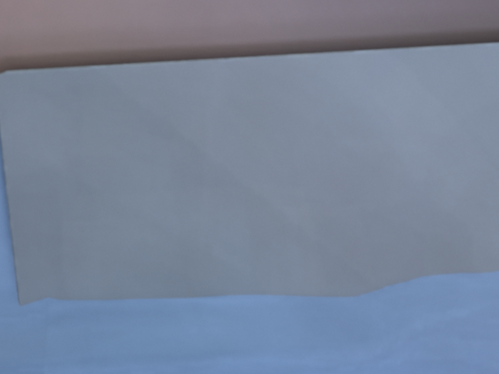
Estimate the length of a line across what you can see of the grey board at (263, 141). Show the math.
Real size ≈ 7.4 cm
Edges: (258, 56), (272, 295)
Apparent size = √((272 - 258)² + (295 - 56)²) = 239 px
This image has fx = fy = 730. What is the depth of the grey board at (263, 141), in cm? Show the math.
Depth = focal length · real size / apparent size = 730 · 7.4 / 239 = 22.6 cm
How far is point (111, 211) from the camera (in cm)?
21.8
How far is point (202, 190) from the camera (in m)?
0.222
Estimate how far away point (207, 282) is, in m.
0.222
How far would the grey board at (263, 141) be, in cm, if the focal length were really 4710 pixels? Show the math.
Depth = focal length · real size / apparent size = 4710 · 7.4 / 239 = 145.8 cm
